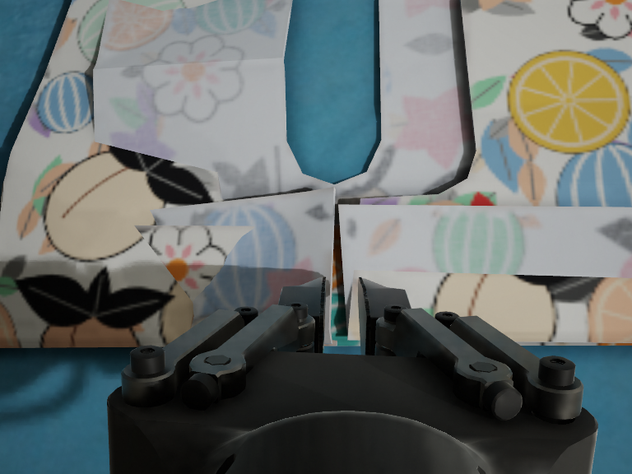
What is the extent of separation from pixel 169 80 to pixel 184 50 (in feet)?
0.055

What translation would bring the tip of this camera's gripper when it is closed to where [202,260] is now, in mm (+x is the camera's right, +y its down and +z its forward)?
(-57, -7, 37)

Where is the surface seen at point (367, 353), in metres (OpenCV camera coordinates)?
(0.014, 0.032, 0.182)

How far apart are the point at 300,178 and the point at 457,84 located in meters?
0.082

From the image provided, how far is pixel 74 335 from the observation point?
27.8 cm

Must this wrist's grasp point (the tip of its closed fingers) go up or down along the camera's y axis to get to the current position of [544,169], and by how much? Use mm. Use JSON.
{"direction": "up", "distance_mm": 45}

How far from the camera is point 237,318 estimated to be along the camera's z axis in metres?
0.157

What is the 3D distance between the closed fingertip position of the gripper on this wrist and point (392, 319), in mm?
72

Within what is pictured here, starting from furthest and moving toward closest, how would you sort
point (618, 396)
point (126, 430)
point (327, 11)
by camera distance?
point (327, 11)
point (618, 396)
point (126, 430)

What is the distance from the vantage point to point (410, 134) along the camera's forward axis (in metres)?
0.291

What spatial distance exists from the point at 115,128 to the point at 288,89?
82 millimetres

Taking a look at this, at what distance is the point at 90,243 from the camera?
287mm

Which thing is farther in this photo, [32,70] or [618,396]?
[32,70]

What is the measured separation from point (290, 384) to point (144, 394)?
29 mm

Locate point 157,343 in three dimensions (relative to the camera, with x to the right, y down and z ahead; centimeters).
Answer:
(-6.5, 4.3, 27.1)

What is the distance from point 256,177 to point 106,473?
13.7cm

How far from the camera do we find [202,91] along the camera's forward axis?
30.2cm

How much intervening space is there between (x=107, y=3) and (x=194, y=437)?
0.913ft

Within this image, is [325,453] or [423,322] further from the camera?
[423,322]

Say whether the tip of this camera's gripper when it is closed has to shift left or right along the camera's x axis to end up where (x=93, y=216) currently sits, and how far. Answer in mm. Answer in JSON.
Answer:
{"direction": "left", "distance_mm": 107}

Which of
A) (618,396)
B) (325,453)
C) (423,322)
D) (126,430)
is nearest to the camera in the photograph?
(325,453)

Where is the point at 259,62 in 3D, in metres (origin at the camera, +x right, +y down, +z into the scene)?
(-0.025, -0.078, 0.299)

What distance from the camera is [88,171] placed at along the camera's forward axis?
0.986 feet

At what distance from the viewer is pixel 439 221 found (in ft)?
0.867

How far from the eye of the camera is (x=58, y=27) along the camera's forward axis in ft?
1.130

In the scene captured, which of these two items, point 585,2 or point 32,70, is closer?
point 585,2

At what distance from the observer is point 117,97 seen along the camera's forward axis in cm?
30.8
